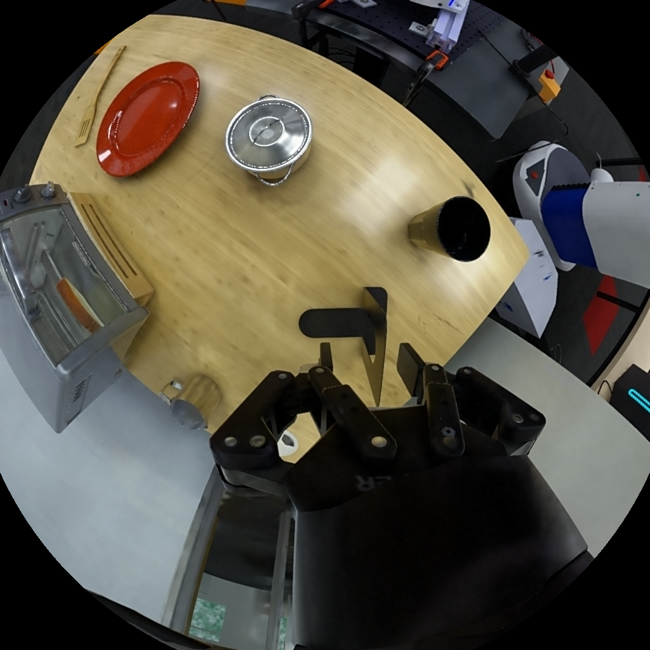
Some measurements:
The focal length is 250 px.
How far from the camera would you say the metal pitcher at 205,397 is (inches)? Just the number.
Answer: 15.4
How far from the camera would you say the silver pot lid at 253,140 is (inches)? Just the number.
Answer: 9.9
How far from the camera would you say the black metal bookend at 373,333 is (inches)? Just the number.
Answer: 16.0
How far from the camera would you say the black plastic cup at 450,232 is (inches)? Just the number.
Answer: 12.2
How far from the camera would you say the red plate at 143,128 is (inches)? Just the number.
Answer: 10.4
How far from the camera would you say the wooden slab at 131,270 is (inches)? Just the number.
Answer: 13.2
